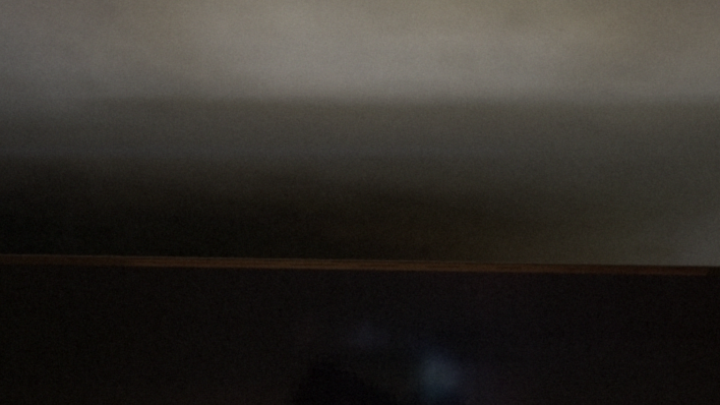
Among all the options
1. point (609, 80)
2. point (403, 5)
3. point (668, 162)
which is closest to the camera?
point (403, 5)

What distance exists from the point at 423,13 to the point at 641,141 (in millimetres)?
88

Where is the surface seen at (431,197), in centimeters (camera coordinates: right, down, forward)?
(2.2, -0.2, 27.4)

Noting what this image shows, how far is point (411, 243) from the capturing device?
1.069 feet

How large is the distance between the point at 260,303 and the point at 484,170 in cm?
9.4

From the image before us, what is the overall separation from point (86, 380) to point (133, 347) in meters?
0.011

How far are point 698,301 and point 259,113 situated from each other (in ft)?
0.349

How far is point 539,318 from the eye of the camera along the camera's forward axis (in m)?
0.178

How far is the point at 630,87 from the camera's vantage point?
198 mm

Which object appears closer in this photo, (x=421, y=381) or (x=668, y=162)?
(x=421, y=381)

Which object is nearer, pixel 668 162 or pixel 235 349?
pixel 235 349

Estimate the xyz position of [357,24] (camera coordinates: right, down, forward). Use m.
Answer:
(0.000, -0.034, 0.172)

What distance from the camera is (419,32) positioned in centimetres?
17.5

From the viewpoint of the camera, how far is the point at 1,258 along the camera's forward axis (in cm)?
18.4

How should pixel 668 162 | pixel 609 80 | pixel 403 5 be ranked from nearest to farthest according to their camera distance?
pixel 403 5
pixel 609 80
pixel 668 162

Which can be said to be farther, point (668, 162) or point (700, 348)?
point (668, 162)

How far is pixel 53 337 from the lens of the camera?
0.179 metres

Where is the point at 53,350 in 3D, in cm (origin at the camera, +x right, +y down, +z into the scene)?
(-5.9, 2.8, 17.8)

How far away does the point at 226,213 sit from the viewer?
0.292 m

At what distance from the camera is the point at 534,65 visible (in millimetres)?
188

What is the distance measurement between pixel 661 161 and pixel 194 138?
0.125m

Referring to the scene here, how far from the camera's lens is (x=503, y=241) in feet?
1.059

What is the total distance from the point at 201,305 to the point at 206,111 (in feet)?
0.175
